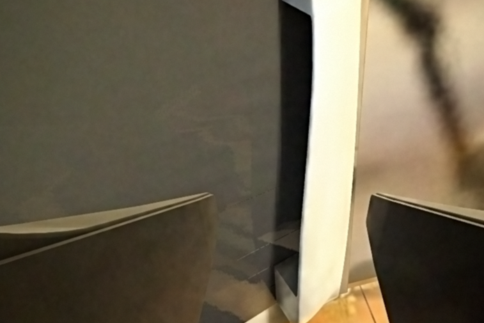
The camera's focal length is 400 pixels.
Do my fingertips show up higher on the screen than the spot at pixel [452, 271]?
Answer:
Yes.
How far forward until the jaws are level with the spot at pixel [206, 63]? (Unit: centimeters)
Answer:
3.6 centimeters.
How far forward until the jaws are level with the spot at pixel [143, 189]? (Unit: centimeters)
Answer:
1.9 centimeters.
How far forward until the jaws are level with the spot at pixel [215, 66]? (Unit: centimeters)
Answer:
3.7 centimeters.
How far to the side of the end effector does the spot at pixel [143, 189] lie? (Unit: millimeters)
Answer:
Left by 48 millimeters.
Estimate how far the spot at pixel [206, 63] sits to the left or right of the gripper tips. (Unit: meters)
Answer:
Left by 0.026 meters.
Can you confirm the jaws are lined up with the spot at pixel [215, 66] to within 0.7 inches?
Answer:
No.
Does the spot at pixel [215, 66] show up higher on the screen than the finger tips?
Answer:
Yes.
